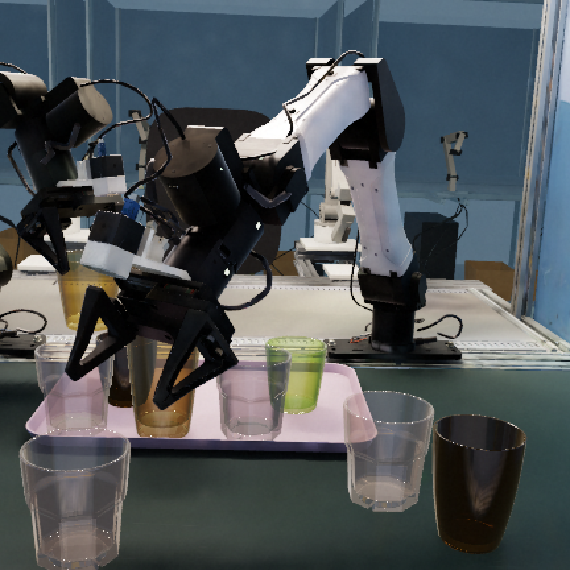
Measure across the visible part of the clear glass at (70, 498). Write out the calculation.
True size ~ 7.3 cm
Edge pixels: (25, 498), (124, 498)
Size in the image = 124 - 25 = 99 px
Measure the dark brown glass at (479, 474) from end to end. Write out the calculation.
True size ~ 11.5 cm
Edge pixels: (479, 415), (479, 553)
Size in the image = 553 - 415 = 138 px
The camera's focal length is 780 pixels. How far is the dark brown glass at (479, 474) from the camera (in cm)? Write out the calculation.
Distance = focal length * true size / size in the image = 780 * 11.5 / 138 = 65.0 cm
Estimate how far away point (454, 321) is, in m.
1.391
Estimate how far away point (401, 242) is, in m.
1.077
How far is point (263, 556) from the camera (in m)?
0.635
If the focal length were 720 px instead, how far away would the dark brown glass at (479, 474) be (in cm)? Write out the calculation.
Distance = focal length * true size / size in the image = 720 * 11.5 / 138 = 60.0 cm
